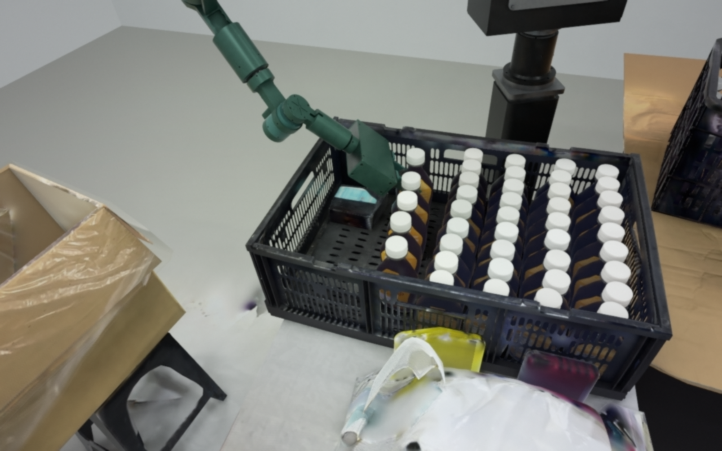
<question>Find the distance between the point at [512, 420] and the camera.</question>
<answer>approximately 0.582 meters</answer>
<question>I need to know which is nearer the camera, the black crate at [704, 207] or the black plastic stool at [117, 409].</question>
<answer>the black crate</answer>
<question>Can you tell me which is farther away, the point at [384, 441] or the point at [546, 39]?</question>
<answer>the point at [546, 39]</answer>
<question>What's the camera depth reading for the point at [557, 162]?</question>
<answer>approximately 0.887 meters</answer>
<question>Identify the one closer to the camera: the point at [643, 246] or the point at [66, 296].</question>
<answer>the point at [643, 246]</answer>
<question>Depth of the point at [616, 12] from the viewer?</question>
<answer>approximately 1.039 meters</answer>
